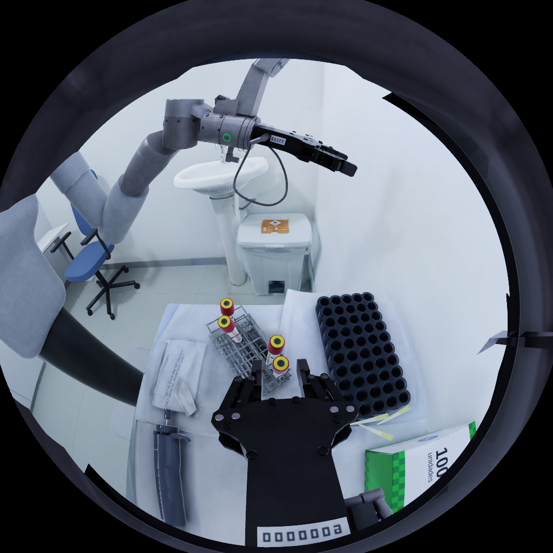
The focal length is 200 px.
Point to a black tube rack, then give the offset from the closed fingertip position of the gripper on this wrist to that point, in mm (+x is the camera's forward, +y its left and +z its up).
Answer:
(363,343), offset (78, -116, -11)

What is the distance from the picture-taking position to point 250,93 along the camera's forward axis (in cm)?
18.6

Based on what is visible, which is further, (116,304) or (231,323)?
(116,304)

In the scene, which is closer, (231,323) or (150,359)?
(231,323)

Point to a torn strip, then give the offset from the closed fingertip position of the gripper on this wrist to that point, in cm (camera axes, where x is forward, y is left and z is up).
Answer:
(187, 398), offset (3.4, 11.6, -7.3)

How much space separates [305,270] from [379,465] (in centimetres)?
141.2

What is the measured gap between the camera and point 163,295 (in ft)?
4.444

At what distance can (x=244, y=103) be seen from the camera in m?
0.199

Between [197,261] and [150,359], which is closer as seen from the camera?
[150,359]

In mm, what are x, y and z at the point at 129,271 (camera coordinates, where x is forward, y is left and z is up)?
(1564, 1409, 44)

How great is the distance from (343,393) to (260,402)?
0.129 metres

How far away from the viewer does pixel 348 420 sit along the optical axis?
0.091 meters

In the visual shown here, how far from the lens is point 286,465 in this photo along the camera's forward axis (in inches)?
2.60

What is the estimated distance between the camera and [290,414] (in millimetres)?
101

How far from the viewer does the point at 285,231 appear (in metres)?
1.002

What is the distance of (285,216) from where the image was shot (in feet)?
3.683

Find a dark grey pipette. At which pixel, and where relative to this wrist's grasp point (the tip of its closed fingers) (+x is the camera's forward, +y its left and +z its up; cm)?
(166, 451), offset (-3.2, 12.5, -11.2)

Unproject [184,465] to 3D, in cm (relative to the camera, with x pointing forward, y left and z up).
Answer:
(14.3, 10.9, -22.5)

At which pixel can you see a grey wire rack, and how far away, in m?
(262, 337), 0.260 m

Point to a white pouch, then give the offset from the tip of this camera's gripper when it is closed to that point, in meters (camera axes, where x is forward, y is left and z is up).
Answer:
[191, 372], offset (0.062, 0.116, -0.049)

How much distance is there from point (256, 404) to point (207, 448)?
14.9cm

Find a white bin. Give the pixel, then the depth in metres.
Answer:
[269, 237], 0.979 metres

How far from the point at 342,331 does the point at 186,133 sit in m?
0.369
